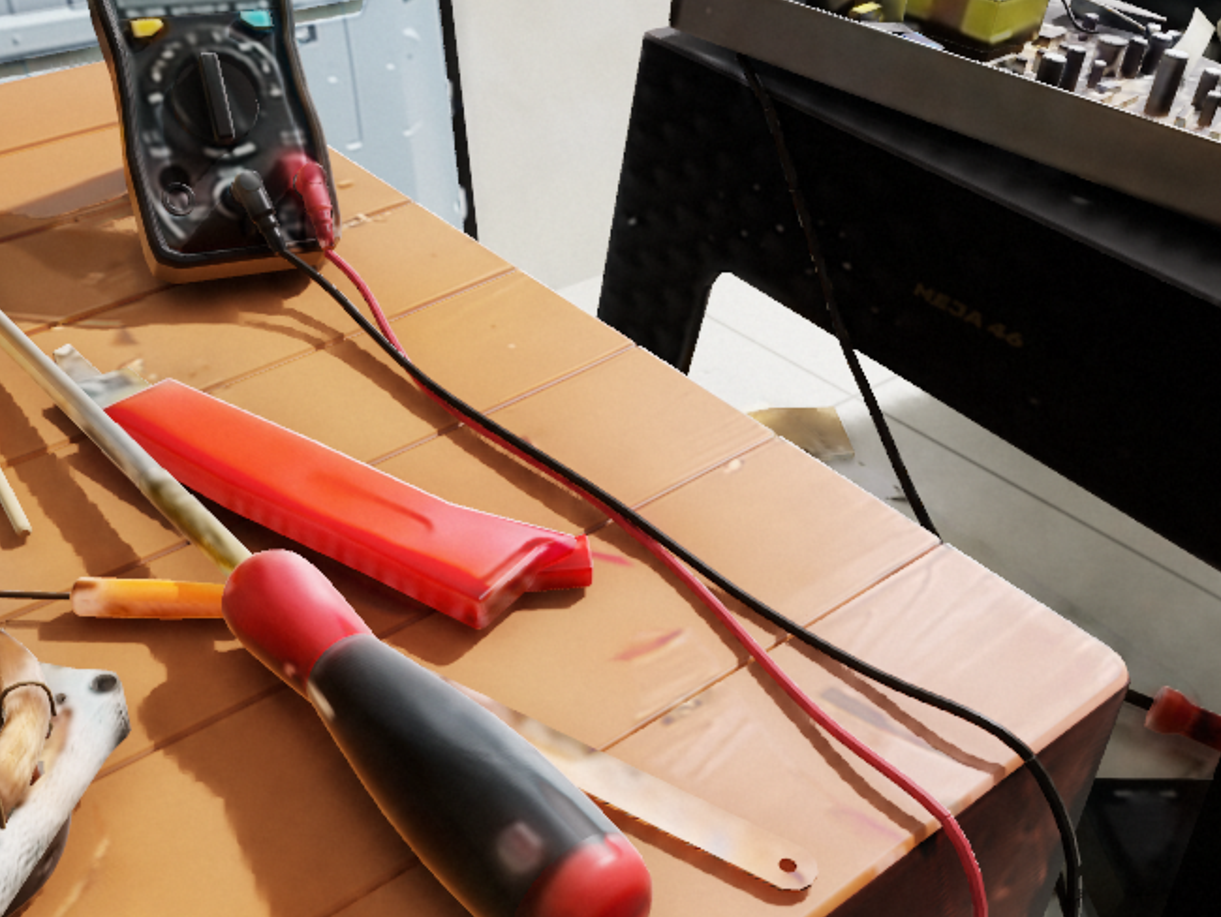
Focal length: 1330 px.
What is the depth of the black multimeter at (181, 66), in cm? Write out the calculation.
Real size ≈ 5.8 cm
Opposite edges: (111, 82), (296, 42)
Size in the image = √((296 − 111)² + (82 − 42)²) = 189 px
Depth = focal length × real size / size in the image = 1330 × 5.8 / 189 = 40.8 cm
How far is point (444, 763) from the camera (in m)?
0.238
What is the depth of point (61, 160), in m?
0.479
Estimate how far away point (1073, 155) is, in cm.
49.5
